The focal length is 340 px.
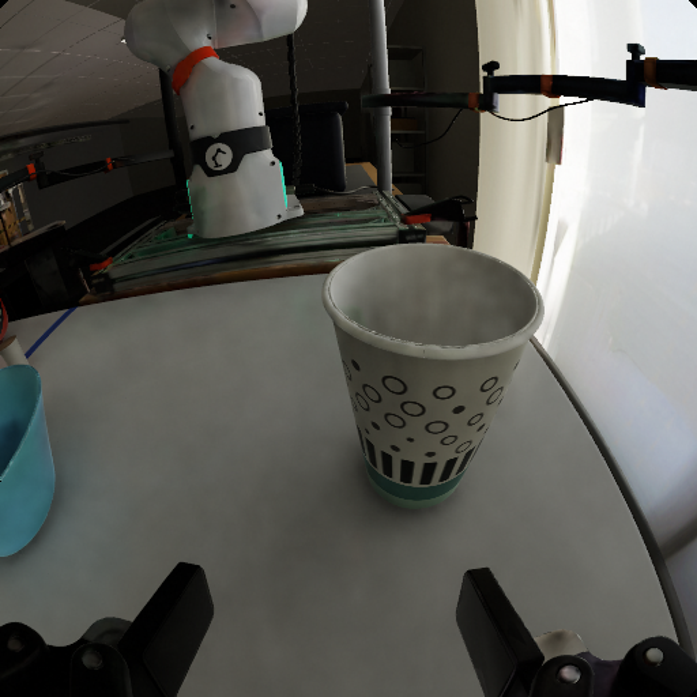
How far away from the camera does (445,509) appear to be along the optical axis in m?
0.16

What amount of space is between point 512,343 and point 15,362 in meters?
0.48

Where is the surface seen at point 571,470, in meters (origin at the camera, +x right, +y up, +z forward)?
(0.139, -0.076, 0.168)

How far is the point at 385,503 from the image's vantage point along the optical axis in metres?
0.17

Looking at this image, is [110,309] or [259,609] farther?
[110,309]

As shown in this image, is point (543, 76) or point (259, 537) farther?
point (543, 76)

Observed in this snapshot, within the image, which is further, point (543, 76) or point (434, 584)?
point (543, 76)

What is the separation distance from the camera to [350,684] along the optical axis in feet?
0.30

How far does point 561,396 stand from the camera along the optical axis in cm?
21.8

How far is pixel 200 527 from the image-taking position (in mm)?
157

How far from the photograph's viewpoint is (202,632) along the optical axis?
6.3 centimetres

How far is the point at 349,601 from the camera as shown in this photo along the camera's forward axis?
4.94 inches

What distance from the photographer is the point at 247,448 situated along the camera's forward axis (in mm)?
204

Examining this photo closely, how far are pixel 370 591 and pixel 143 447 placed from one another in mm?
180

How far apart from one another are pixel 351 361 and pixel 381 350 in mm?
19

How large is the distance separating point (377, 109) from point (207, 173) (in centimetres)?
38.1

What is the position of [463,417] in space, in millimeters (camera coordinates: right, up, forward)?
(39, -23, 108)
